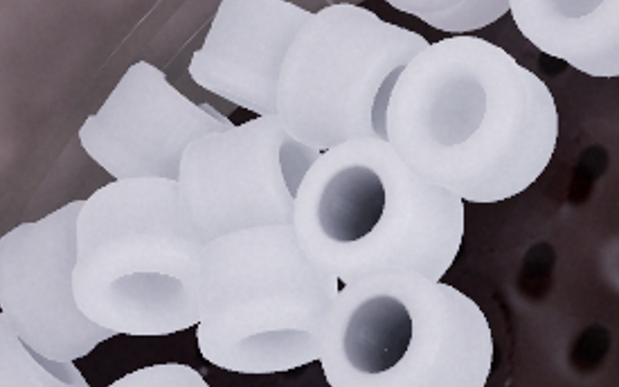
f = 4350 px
[INFO] Distance (the point at 104,52, the white cap seen at 428,336) (m): 0.08
[INFO] distance camera to the white cap seen at 428,336 (m): 0.67
[INFO] the point at 338,196 distance to camera (m): 0.70
[INFO] the point at 496,318 / the point at 341,280 distance (m): 0.03
[INFO] depth at the point at 271,230 (m): 0.69
[INFO] camera-to-point at 496,318 distance (m): 0.69
